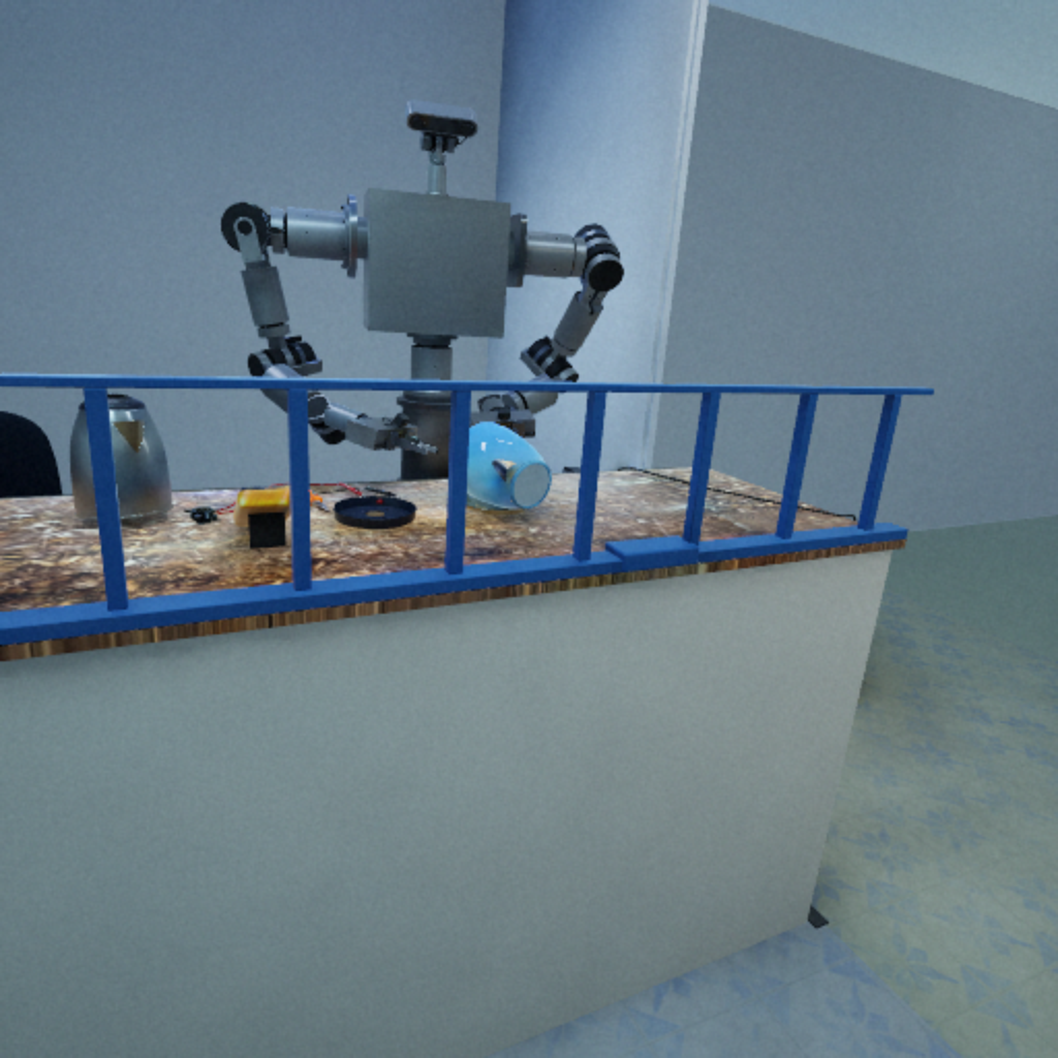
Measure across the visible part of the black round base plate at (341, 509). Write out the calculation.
True size: about 16.3 cm
Edge pixels: (333, 512), (415, 512)
Size in pixels = 415 - 333 = 82 px
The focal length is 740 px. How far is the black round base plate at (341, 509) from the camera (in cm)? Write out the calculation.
Depth = focal length * true size / size in pixels = 740 * 16.3 / 82 = 147.1 cm
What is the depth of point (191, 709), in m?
0.970
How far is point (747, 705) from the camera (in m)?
1.461
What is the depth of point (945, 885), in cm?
196.0
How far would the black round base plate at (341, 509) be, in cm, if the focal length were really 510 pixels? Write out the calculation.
Depth = focal length * true size / size in pixels = 510 * 16.3 / 82 = 101.4 cm
